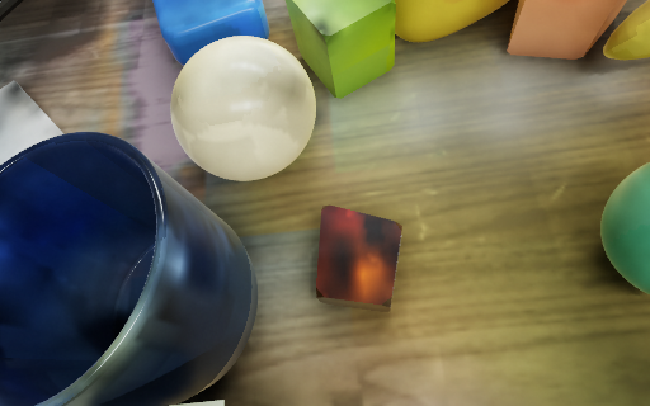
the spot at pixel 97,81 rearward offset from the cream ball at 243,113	0.11 metres
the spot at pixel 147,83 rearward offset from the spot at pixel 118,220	0.09 metres
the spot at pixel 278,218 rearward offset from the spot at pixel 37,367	0.08 metres
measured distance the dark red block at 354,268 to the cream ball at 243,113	0.09 metres
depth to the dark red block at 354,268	0.19 metres
